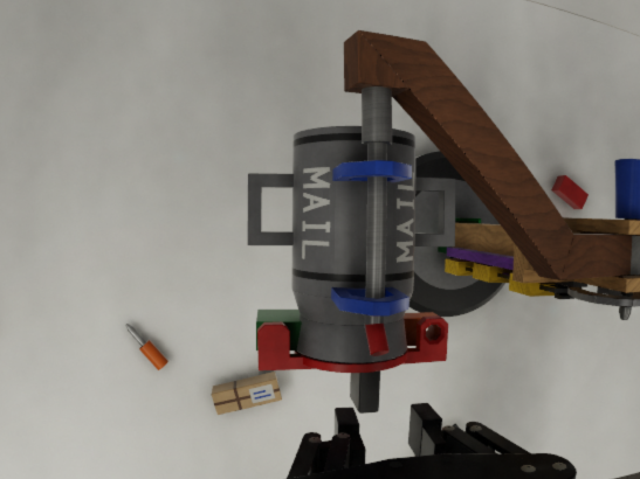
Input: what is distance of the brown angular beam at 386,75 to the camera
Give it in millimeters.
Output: 169 mm
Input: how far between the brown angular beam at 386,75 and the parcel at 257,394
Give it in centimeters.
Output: 36 cm
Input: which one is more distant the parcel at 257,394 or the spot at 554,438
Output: the spot at 554,438
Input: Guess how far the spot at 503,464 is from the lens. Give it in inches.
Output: 5 in
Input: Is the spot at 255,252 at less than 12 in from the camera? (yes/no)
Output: no
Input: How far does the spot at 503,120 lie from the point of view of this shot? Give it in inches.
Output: 20 in
